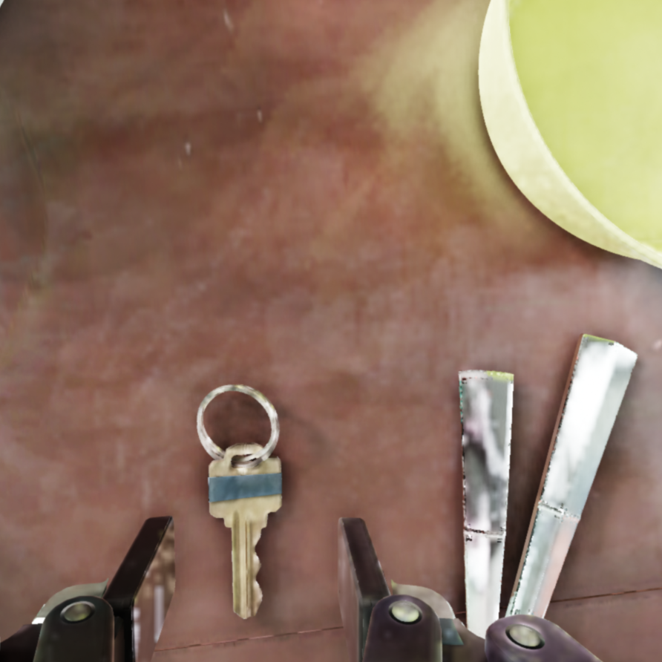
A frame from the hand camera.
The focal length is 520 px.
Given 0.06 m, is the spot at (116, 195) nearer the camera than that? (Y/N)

N

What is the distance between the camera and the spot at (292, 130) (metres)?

0.148

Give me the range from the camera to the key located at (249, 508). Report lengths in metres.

0.154

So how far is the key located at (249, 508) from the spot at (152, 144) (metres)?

0.110

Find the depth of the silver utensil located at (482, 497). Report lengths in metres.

0.156

